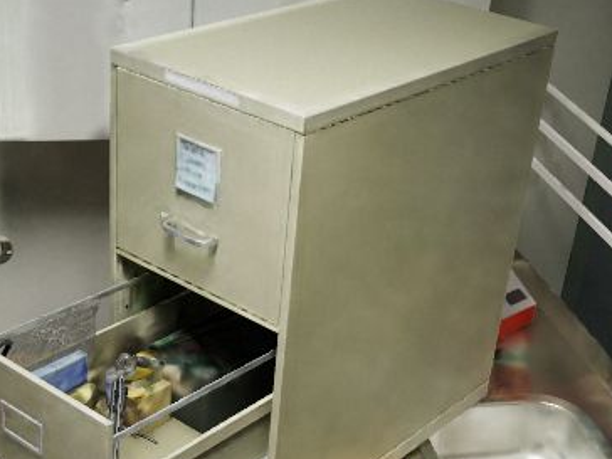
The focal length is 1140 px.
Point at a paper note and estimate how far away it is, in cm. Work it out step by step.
Pixel: (189, 177)
Opposite edges: (193, 194), (199, 148)
Size in pixels = √((199 − 193)² + (194 − 148)²) = 46 px
Real size ≈ 7.2 cm
Distance = focal length × real size ÷ size in pixels = 1140 × 7.2 ÷ 46 = 178.4 cm
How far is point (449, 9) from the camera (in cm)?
206.2
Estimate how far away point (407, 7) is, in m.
2.052
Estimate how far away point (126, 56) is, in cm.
170.1
